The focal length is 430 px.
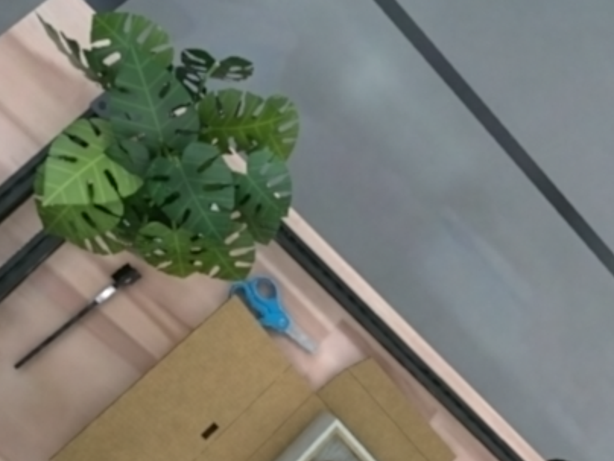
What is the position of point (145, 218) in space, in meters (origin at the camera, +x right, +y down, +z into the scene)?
(-0.112, -0.006, 0.294)

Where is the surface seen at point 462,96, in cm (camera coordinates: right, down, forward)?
(55.8, -46.0, 167.2)

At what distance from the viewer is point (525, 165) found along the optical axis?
1.70 meters

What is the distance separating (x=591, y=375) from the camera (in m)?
1.63

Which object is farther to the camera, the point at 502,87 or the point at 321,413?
the point at 502,87

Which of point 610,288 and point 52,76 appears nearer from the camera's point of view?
point 52,76

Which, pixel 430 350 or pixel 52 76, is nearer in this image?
pixel 52 76

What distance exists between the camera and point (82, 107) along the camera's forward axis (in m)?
0.47

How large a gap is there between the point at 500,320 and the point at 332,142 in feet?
2.86

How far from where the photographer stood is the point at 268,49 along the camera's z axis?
1.48m

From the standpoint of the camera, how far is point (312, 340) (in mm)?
488

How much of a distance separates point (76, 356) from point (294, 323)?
0.23 metres

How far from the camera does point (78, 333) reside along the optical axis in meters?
0.42

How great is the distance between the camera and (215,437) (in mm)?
416

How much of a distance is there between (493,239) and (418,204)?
32.0cm

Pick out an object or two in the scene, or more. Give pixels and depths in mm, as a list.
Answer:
- green plant (181,200): 271 mm
- blue scissors (280,318): 473 mm
- black brush (132,276): 440 mm

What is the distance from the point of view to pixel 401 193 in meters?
1.53

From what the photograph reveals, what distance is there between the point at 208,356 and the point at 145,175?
0.21 m
